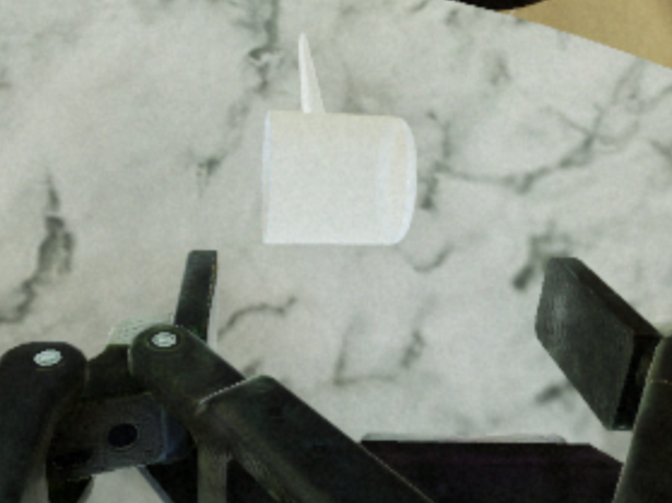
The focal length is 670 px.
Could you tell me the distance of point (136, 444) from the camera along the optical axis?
4.37 inches

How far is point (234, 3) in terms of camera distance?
287mm

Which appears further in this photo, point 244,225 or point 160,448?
point 244,225

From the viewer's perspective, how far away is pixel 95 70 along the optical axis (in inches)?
10.42

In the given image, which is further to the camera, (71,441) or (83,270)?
(83,270)

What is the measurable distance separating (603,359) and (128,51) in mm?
216

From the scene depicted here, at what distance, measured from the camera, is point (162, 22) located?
0.278 meters

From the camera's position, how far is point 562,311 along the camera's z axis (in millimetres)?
158

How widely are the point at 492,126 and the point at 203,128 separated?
0.118 metres

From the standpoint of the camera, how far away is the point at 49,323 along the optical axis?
0.744 feet

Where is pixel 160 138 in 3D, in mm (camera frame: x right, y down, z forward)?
(-70, -45, 258)

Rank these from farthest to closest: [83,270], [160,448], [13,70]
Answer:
1. [13,70]
2. [83,270]
3. [160,448]

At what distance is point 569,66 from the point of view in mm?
299

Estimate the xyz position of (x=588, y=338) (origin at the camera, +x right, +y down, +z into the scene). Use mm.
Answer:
(51, 18, 148)

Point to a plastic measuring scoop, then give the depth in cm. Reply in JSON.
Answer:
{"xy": [352, 191], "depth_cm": 21.6}

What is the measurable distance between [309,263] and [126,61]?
115 mm

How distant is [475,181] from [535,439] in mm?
179

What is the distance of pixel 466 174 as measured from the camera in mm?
272
